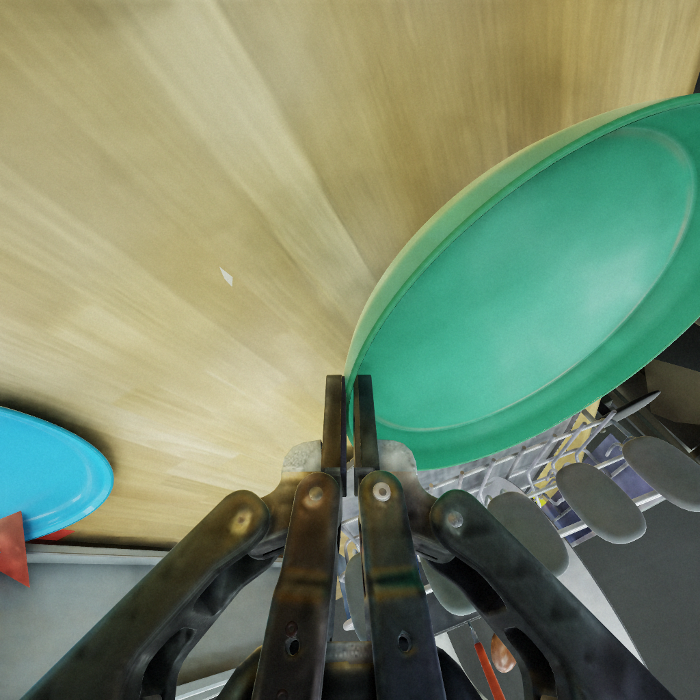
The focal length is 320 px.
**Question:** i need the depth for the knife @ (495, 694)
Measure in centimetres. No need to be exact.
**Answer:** 39 centimetres

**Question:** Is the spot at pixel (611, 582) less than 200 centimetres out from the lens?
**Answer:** Yes

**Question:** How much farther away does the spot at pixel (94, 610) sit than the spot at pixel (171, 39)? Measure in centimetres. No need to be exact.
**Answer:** 16 centimetres

